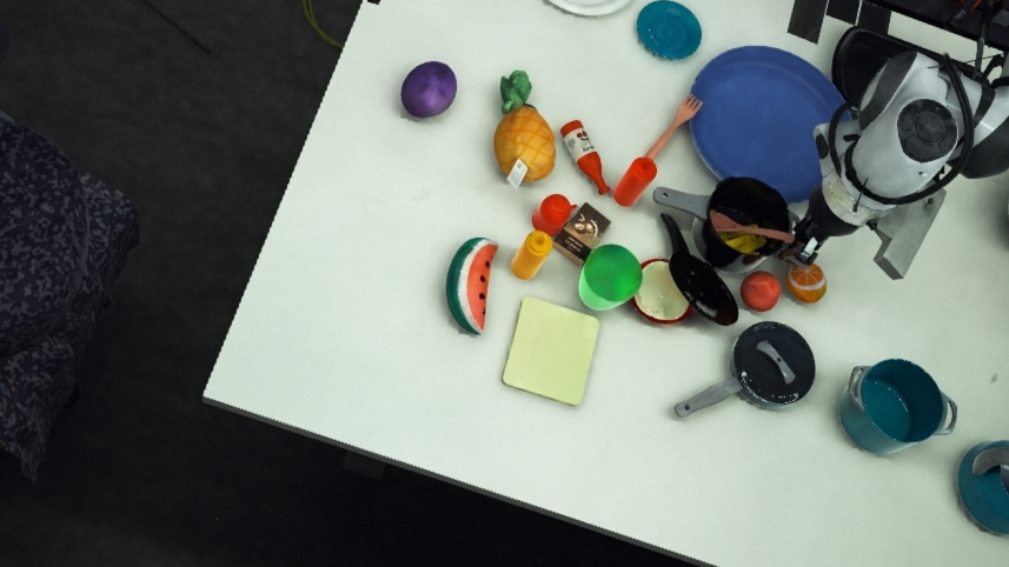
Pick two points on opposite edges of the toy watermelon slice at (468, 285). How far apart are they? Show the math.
Real size ≈ 11.9 cm
Edges: (461, 325), (477, 237)
Size in the image = √((477 − 461)² + (325 − 237)²) = 89 px
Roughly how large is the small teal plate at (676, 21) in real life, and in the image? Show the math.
Real size ≈ 9.9 cm
Edges: (645, 5), (693, 53)
Size in the image = √((693 − 645)² + (53 − 5)²) = 68 px
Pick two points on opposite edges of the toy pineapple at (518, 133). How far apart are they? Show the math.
Real size ≈ 13.5 cm
Edges: (500, 91), (539, 179)
Size in the image = √((539 − 500)² + (179 − 91)²) = 96 px
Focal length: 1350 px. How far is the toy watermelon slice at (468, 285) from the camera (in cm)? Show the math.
Distance = focal length × real size / size in the image = 1350 × 11.9 / 89 = 180.5 cm
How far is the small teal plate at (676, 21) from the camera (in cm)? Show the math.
Distance = focal length × real size / size in the image = 1350 × 9.9 / 68 = 196.5 cm
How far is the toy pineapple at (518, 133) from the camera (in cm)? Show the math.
Distance = focal length × real size / size in the image = 1350 × 13.5 / 96 = 189.8 cm
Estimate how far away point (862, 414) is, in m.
1.72
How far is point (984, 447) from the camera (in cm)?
176.9
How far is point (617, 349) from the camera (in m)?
1.76
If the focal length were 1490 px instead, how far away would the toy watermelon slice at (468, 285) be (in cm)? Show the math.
Distance = focal length × real size / size in the image = 1490 × 11.9 / 89 = 199.2 cm
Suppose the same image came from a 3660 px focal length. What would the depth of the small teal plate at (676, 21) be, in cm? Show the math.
Distance = focal length × real size / size in the image = 3660 × 9.9 / 68 = 532.9 cm
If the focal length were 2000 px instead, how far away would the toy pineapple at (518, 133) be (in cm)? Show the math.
Distance = focal length × real size / size in the image = 2000 × 13.5 / 96 = 281.2 cm
